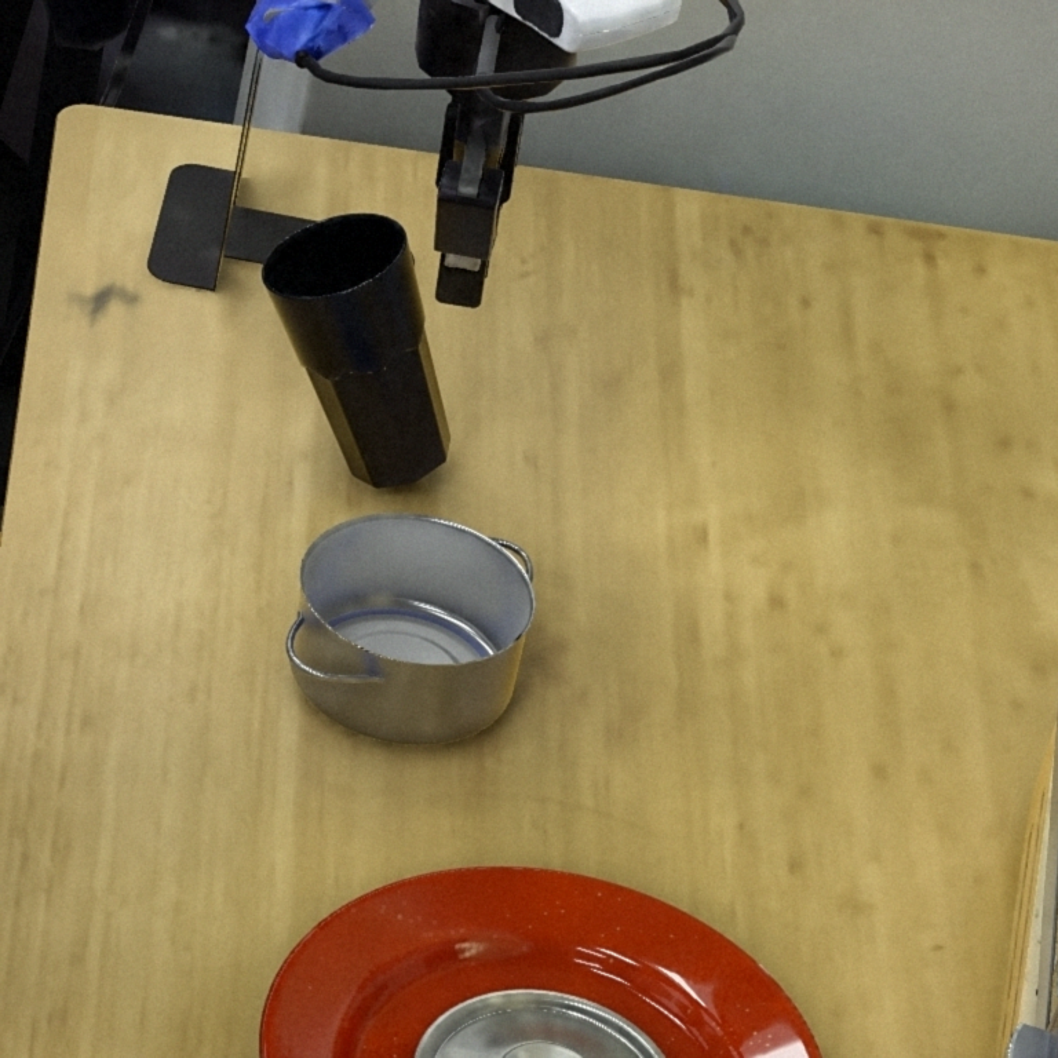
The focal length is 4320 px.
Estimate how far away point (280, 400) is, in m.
2.301
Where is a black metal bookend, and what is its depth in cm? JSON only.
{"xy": [196, 250], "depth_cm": 239.0}
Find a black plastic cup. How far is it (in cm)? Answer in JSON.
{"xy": [385, 438], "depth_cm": 222.4}
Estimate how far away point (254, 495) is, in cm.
223.3
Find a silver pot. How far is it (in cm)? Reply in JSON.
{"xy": [407, 644], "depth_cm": 216.0}
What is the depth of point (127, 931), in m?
1.965
